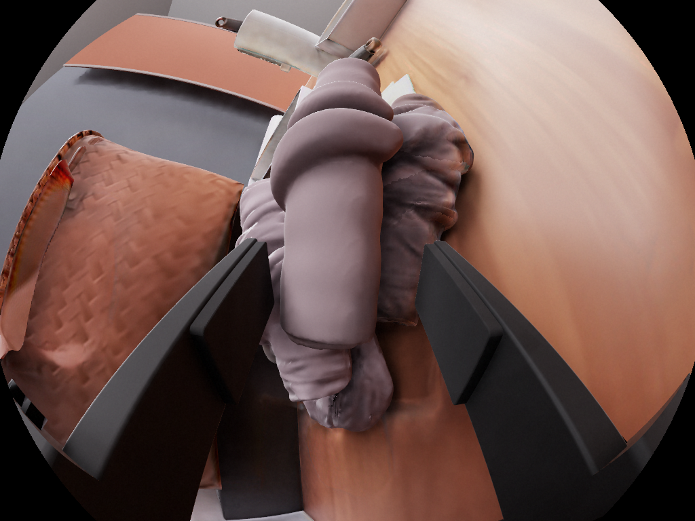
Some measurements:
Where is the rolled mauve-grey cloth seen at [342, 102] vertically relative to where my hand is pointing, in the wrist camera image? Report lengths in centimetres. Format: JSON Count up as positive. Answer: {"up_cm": 5.2}
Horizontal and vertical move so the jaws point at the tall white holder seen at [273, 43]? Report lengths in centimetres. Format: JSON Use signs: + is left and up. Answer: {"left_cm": 10.0, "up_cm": 21.2}
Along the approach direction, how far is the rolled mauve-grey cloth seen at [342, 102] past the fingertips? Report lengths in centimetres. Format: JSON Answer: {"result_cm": 1.2}
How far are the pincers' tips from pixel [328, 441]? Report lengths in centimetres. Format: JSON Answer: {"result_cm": 15.5}
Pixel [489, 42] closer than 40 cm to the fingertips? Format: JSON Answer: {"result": true}
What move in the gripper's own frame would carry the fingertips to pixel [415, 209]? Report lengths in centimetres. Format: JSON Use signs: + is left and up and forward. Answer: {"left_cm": -2.8, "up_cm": 1.5, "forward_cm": 2.6}
